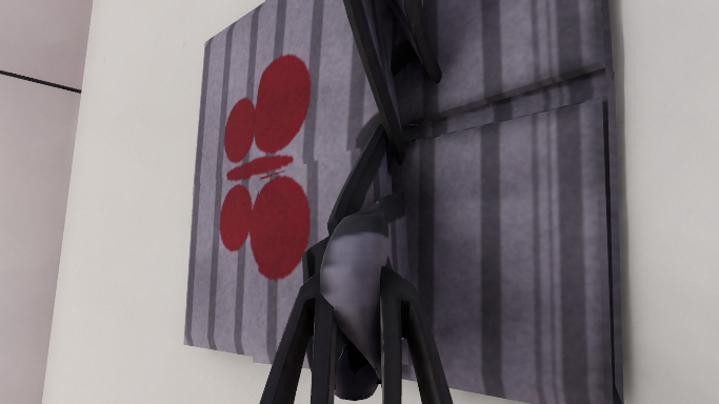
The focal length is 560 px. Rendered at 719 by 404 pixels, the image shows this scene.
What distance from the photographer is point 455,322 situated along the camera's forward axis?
174mm

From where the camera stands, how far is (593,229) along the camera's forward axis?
5.69 inches

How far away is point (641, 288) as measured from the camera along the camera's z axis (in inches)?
5.64

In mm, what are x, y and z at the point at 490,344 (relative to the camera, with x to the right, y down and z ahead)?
(38, 42, 164)

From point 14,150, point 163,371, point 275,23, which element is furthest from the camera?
point 14,150

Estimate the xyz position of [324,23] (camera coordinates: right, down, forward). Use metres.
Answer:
(-0.014, -0.073, 0.230)

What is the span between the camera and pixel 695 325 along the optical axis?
13.3 centimetres

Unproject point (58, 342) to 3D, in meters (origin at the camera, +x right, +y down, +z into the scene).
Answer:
(-0.272, 0.127, 0.508)

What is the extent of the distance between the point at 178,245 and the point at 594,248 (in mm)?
269

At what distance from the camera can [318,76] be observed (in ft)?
0.748

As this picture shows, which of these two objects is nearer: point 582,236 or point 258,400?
point 582,236

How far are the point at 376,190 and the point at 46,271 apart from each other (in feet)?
1.535

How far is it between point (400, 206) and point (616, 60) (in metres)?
0.077

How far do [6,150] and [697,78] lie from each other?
551 mm

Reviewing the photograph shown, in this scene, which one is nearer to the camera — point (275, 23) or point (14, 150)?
point (275, 23)

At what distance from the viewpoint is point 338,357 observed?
12.3 cm

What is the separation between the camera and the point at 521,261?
159 millimetres

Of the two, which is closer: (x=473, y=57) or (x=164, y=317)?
(x=473, y=57)

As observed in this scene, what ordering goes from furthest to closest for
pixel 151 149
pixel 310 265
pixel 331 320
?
pixel 151 149, pixel 310 265, pixel 331 320

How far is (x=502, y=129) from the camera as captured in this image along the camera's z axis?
169 mm

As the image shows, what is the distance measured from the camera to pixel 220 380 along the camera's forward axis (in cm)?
29.2

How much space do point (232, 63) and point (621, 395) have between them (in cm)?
23.0

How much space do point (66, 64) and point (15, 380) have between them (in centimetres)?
30.0
